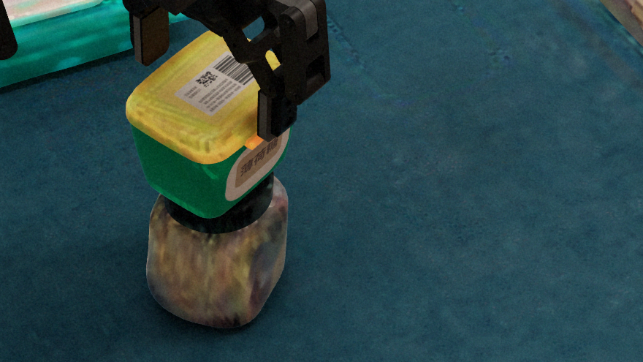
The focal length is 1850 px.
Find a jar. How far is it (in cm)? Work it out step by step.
Pixel: (188, 282)
Opposite edges: (148, 245), (285, 254)
Apparent size = √((285 - 148)² + (254 - 245)²) = 137 px
True size ≈ 8.7 cm
Distance from the camera = focal length · true size / apparent size = 1850 · 8.7 / 137 = 117.5 cm
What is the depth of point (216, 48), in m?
1.067
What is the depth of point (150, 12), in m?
1.040
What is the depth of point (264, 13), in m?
0.998
